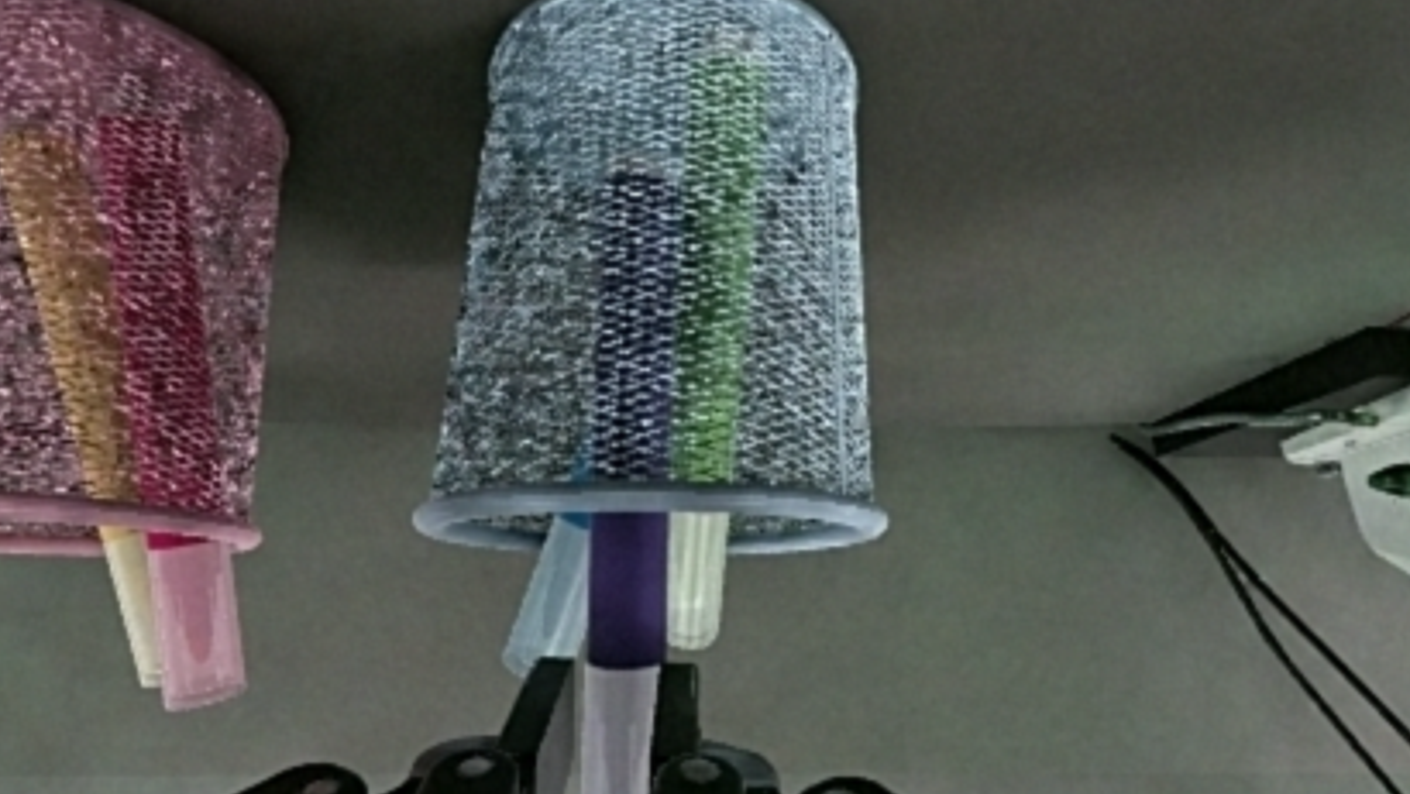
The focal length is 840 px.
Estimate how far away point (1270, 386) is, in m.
0.401
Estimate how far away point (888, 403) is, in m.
0.463
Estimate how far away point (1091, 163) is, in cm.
22.0
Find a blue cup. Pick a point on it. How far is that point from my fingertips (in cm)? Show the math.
Where the fingertips would meet: at (621, 722), depth ≈ 15.8 cm
Blue cup: at (803, 36), depth ≈ 16.7 cm
Ahead = object depth - fingertip depth = 16.7 - 15.8 = 0.9 cm
Right of the fingertips ≈ 3.5 cm
Down from the fingertips ≈ -13.2 cm
Straight-line distance = √(ahead² + right² + down²) = √(0.9² + 3.5² + (-13.2)²) = 13.7 cm
